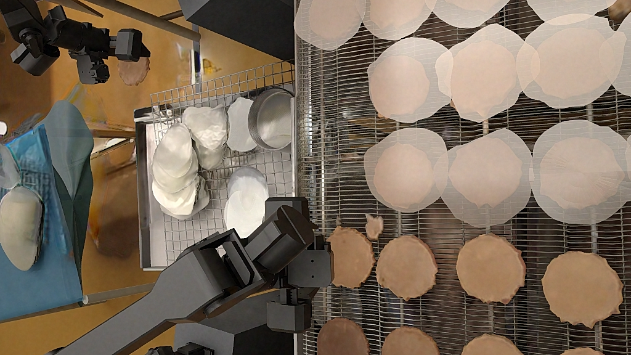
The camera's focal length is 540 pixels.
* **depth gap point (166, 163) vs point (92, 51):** 32 cm
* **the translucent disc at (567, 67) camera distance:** 69 cm
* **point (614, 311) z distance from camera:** 66 cm
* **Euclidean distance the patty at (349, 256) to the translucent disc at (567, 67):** 41 cm
